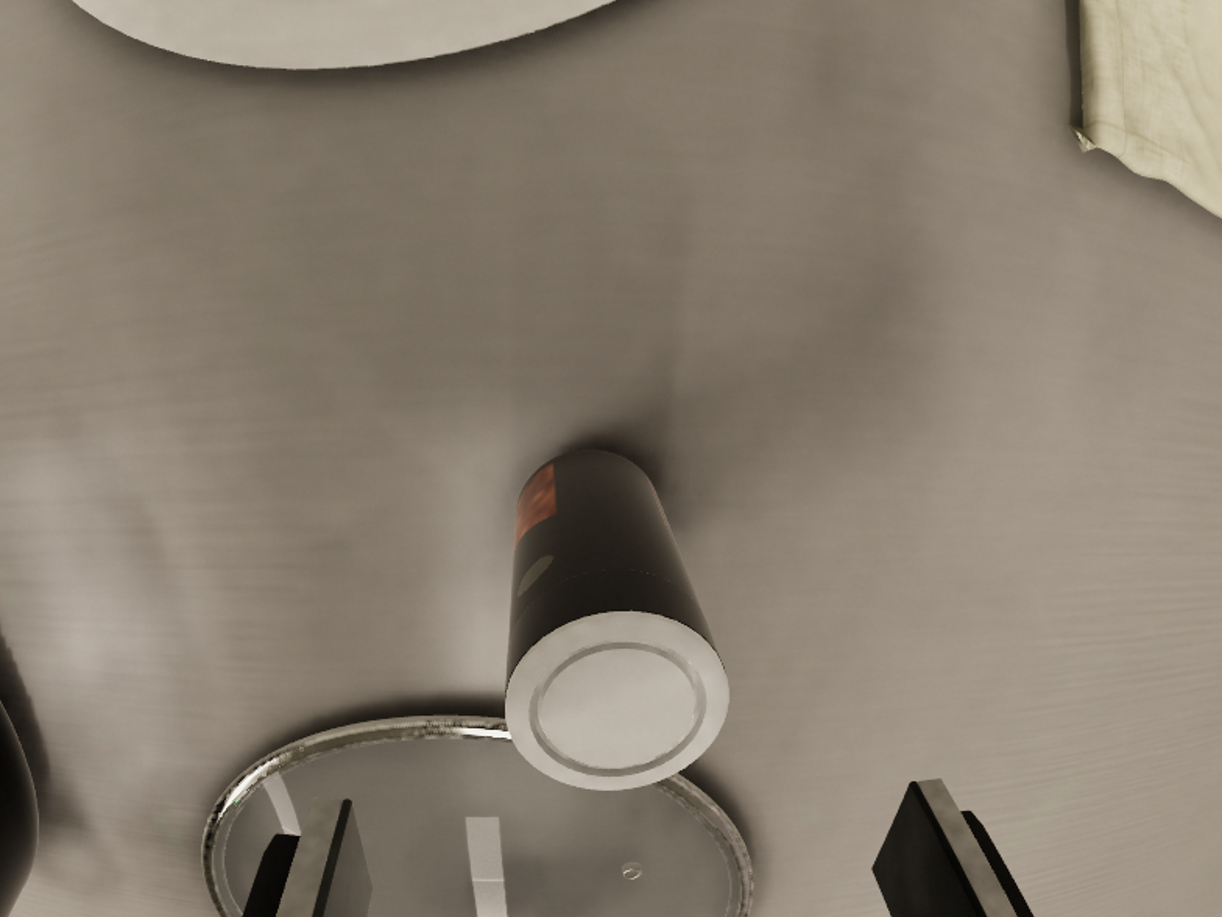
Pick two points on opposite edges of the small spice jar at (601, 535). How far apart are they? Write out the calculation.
Real size ≈ 3.7 cm
Opposite edges: (512, 551), (668, 523)
Size in pixels = √((668 − 512)² + (551 − 523)²) = 158 px
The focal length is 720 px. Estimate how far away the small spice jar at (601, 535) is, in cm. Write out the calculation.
Depth = focal length × real size ÷ size in pixels = 720 × 3.7 ÷ 158 = 16.9 cm
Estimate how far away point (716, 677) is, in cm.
12.4
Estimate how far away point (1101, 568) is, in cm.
21.5
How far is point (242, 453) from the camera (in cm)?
19.7
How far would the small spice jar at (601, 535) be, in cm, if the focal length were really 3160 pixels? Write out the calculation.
Depth = focal length × real size ÷ size in pixels = 3160 × 3.7 ÷ 158 = 74.0 cm
